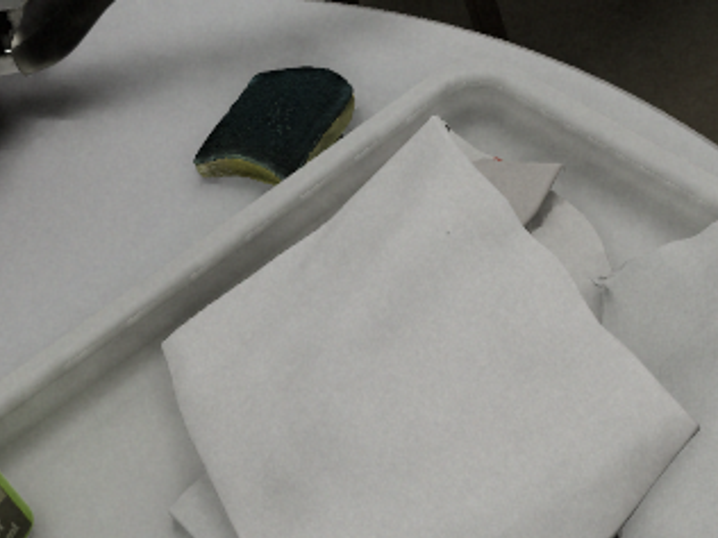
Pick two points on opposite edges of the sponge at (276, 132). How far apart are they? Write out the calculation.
Physical size ≈ 6.5 cm
Endpoints: (243, 176), (325, 68)
Size in pixels = √((325 − 243)² + (176 − 68)²) = 136 px
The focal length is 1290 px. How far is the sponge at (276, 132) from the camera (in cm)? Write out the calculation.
Distance from the camera = focal length × physical size ÷ size in pixels = 1290 × 6.5 ÷ 136 = 61.7 cm
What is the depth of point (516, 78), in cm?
54.8
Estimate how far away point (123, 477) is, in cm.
47.7
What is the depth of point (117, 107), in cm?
63.2
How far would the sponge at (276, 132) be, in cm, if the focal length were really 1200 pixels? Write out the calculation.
Distance from the camera = focal length × physical size ÷ size in pixels = 1200 × 6.5 ÷ 136 = 57.4 cm
